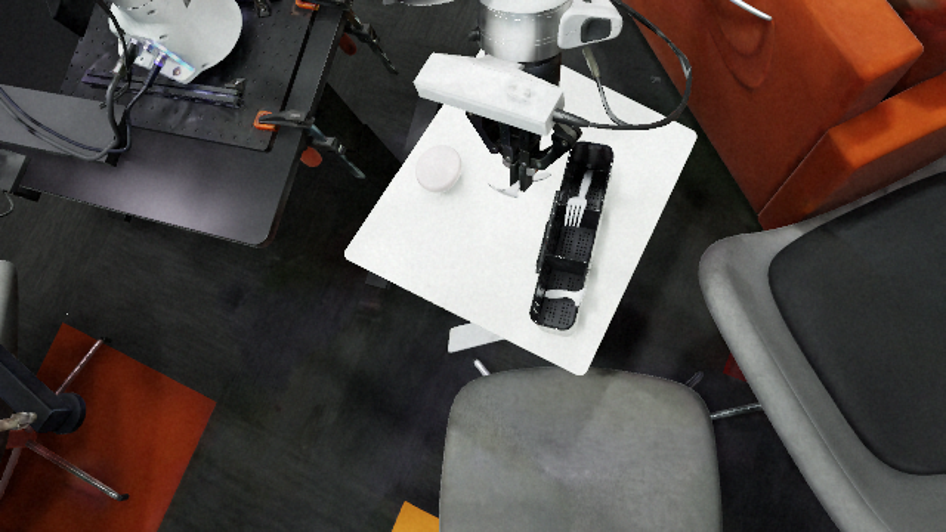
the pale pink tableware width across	3 inches
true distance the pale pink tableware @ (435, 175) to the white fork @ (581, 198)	10 inches
